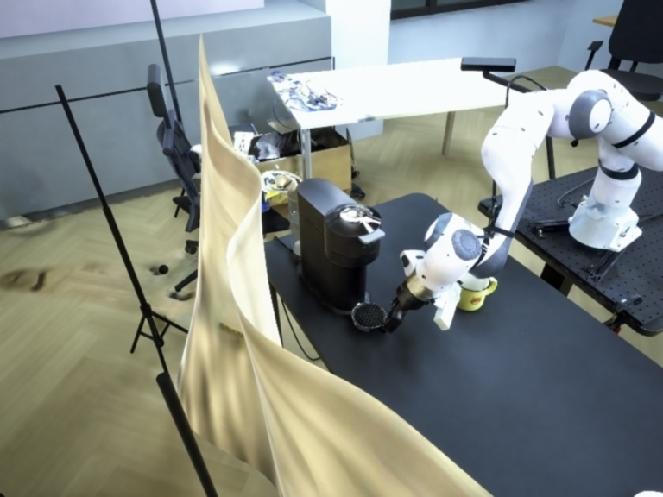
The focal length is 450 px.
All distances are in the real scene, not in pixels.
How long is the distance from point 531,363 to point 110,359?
1.763m

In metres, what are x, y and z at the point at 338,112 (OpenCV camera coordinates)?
(0.039, -0.716, 2.375)

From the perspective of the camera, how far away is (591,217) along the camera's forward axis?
4.425 feet

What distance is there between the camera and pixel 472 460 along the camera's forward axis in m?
0.920

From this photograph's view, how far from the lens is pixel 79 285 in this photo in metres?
2.406

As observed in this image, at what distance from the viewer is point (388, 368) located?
1.094 meters

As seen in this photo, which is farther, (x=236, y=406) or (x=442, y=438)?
(x=236, y=406)

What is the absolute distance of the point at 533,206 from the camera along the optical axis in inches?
63.39

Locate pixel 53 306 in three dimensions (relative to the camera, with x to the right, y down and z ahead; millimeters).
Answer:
(-1411, 295, 2285)

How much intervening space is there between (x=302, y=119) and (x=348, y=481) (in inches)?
80.58

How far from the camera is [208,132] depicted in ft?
3.469

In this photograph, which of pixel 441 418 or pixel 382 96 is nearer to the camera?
pixel 441 418

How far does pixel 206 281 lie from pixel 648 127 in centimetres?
122.9

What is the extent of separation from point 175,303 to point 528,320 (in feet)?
5.616

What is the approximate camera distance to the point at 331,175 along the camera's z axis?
2.644m

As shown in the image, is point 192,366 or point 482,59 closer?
point 482,59

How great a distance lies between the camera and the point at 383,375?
107.9 cm
